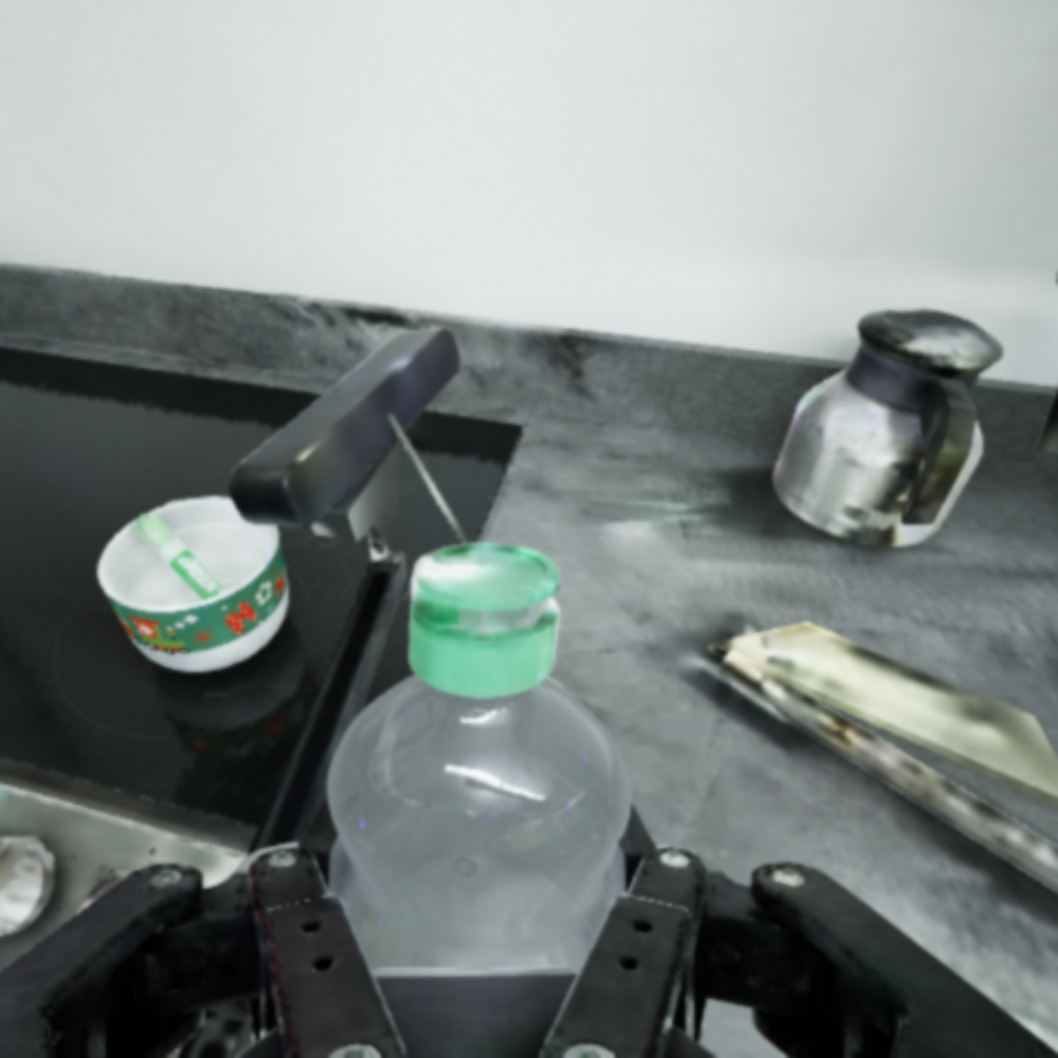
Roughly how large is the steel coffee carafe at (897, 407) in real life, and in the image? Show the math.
Physical span ≈ 21.3 cm
Opposite edges: (850, 539), (932, 311)
Span in the image = sqrt((932 - 850)^2 + (539 - 311)^2) = 242 px
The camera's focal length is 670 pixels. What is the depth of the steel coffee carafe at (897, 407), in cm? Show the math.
Distance from the camera = focal length * physical span / span in the image = 670 * 21.3 / 242 = 59.0 cm
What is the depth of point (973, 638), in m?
0.56
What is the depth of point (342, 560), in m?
0.60
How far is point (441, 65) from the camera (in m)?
0.64
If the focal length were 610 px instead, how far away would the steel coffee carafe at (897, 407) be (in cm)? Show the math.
Distance from the camera = focal length * physical span / span in the image = 610 * 21.3 / 242 = 53.7 cm
